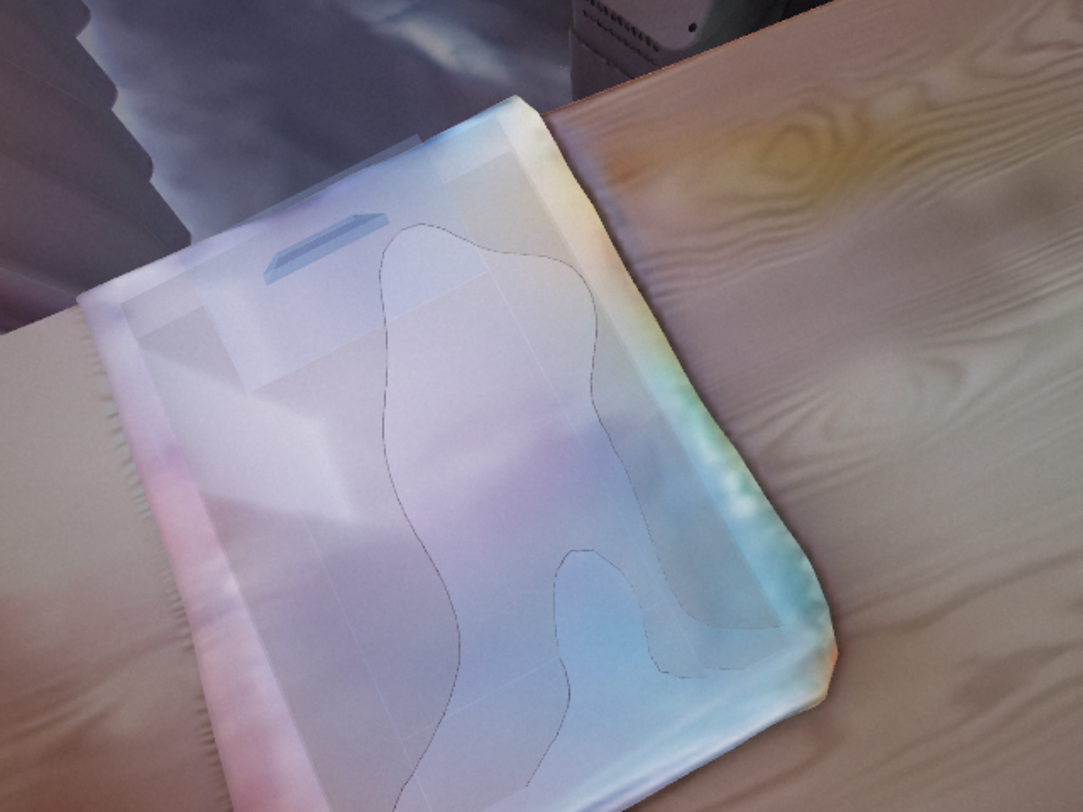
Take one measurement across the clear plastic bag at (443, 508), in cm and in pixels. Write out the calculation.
Physical size: about 37.2 cm
Opposite edges: (278, 203), (561, 726)
Size in pixels = sqrt((561 - 278)^2 + (726 - 203)^2) = 595 px
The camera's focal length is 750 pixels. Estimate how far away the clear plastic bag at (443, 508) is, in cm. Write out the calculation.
Distance from the camera = focal length * physical size / size in pixels = 750 * 37.2 / 595 = 46.9 cm
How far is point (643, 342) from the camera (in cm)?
47.6
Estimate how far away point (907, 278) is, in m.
0.483
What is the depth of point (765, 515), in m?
0.451
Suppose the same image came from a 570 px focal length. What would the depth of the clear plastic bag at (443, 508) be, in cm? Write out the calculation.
Distance from the camera = focal length * physical size / size in pixels = 570 * 37.2 / 595 = 35.6 cm
